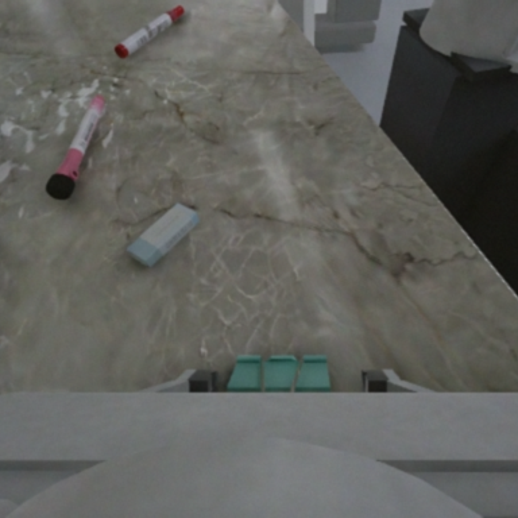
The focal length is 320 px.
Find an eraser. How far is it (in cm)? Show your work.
Location: (138, 250)
Endpoints: (136, 259), (191, 210)
Apparent span = sqrt((191 - 136)^2 + (259 - 210)^2) = 74 px
True span ≈ 5.1 cm
Distance = focal length * true span / apparent span = 320 * 5.1 / 74 = 22.1 cm
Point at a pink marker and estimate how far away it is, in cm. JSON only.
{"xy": [93, 108], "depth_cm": 31.0}
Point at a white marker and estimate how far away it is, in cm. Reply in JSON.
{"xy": [138, 38], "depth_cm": 39.0}
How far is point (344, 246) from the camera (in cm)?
23.1
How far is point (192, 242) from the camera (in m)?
0.23
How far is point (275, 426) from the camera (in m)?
0.09
